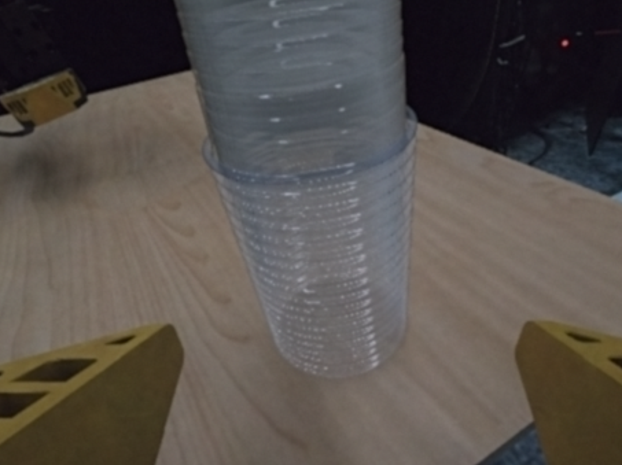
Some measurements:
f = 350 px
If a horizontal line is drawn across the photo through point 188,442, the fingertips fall above it.
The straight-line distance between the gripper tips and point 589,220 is 20.7 cm.
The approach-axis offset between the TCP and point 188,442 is 0.5 cm.
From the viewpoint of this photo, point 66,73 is 30.8 cm away.
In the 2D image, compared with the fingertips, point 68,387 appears lower.
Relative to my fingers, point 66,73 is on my left.
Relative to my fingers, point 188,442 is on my left.
